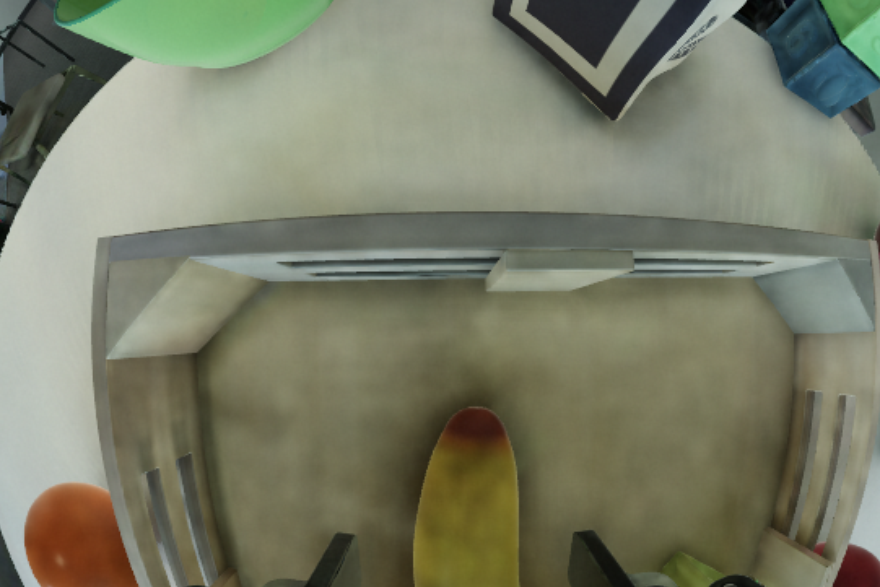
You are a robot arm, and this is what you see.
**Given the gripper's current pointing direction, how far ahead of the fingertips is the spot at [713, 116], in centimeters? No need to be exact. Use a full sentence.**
Along the tool axis, the spot at [713, 116] sits beyond the tool tip by 2cm.

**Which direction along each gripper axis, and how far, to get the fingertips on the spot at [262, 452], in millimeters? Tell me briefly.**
Move the gripper 76mm to the left, 28mm up and 13mm forward.

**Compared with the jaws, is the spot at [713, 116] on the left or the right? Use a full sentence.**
With respect to the fingers, the spot at [713, 116] is located on the right.

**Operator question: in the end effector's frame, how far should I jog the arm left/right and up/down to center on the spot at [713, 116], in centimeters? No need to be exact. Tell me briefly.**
It's 12cm to the right and 18cm up.

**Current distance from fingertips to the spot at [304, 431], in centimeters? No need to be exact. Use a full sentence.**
The gap from the gripper tips to the spot at [304, 431] is around 7cm.

